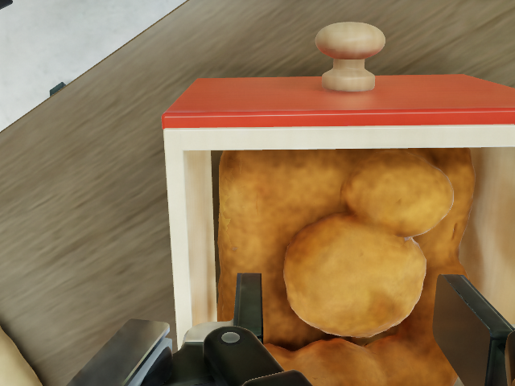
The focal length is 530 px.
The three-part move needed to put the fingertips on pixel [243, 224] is 3.3 cm left, 1.5 cm up and 2.9 cm forward.
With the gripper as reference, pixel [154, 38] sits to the left.
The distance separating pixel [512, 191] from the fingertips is 6.4 cm.
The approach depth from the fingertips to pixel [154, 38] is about 8.6 cm.
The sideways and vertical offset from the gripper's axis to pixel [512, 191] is 5.4 cm right and 3.1 cm up.
